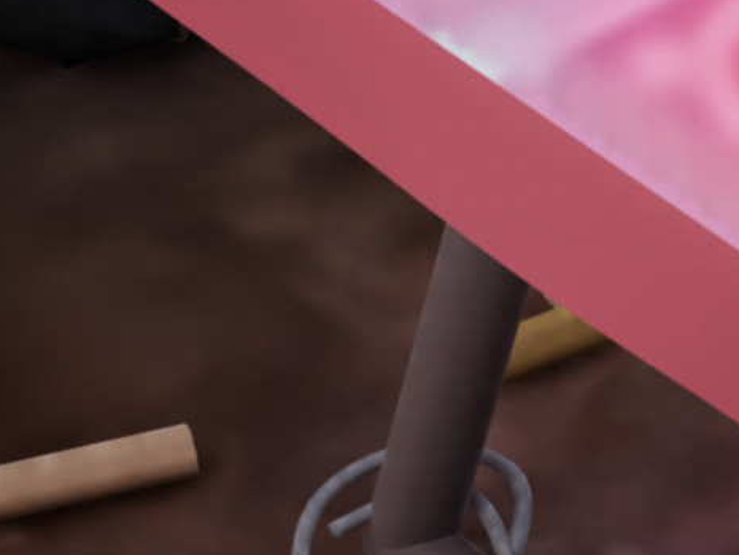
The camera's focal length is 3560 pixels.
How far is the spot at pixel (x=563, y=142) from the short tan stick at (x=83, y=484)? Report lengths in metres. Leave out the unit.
0.418

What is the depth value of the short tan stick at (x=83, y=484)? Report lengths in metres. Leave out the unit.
0.719

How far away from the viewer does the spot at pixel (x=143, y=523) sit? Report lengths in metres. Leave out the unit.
0.718

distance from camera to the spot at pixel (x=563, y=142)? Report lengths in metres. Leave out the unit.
0.311

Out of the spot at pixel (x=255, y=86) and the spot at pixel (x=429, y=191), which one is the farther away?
spot at pixel (x=255, y=86)

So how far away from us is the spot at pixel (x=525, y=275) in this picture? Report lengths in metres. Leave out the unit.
0.324

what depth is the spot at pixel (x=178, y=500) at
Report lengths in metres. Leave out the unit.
0.723

